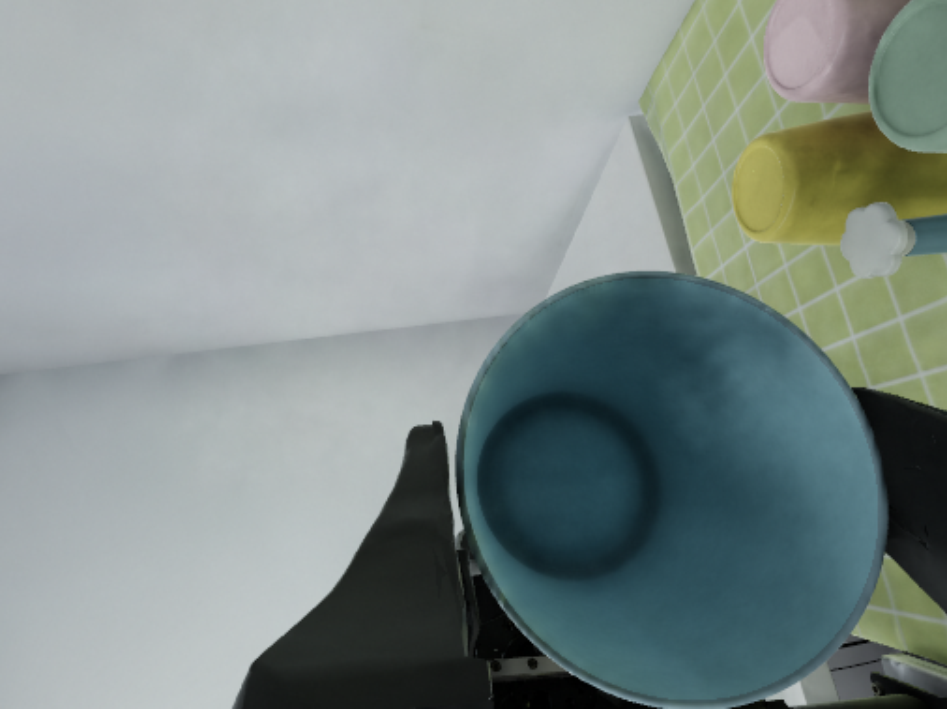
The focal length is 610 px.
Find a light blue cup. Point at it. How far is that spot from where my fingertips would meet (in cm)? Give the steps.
Where the fingertips would meet: pixel (643, 447), depth ≈ 12.1 cm
Light blue cup: pixel (721, 496), depth ≈ 15.2 cm
Forward = object depth - fingertip depth = 15.2 - 12.1 = 3.1 cm
Right of the fingertips ≈ 3.1 cm
Down from the fingertips ≈ 1.8 cm
Straight-line distance = sqrt(forward^2 + right^2 + down^2) = sqrt(3.1^2 + 3.1^2 + 1.8^2) = 4.7 cm
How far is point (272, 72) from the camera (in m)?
0.649
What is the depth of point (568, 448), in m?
0.187
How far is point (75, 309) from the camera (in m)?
1.290
